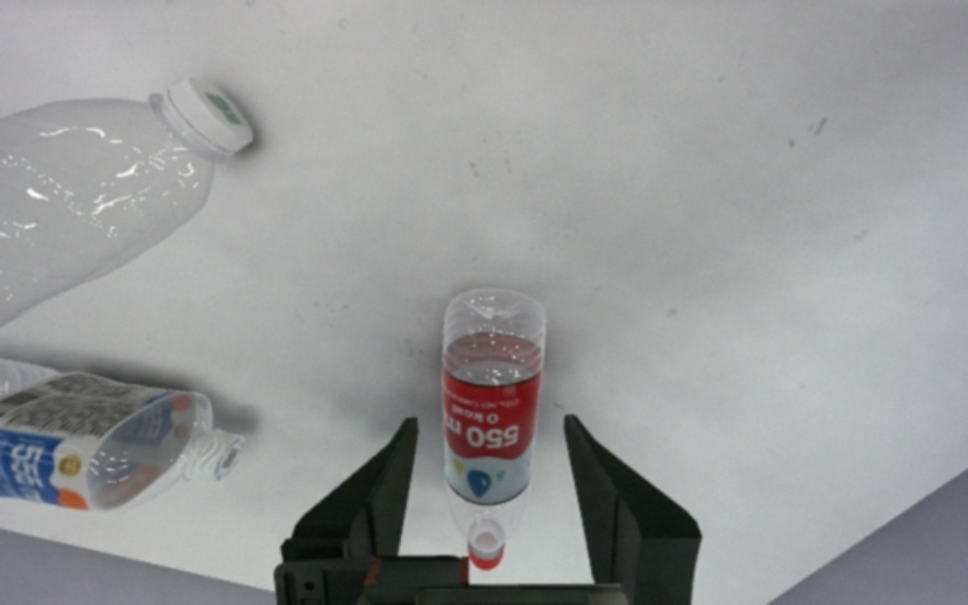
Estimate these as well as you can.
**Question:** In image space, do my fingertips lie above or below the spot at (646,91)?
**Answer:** Below.

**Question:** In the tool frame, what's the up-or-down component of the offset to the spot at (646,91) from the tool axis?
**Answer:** 200 millimeters up.

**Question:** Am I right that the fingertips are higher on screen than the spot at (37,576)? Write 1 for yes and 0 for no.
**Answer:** 1.

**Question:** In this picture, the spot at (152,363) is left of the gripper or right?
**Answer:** Left.

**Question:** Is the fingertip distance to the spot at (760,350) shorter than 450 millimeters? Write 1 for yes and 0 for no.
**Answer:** 1

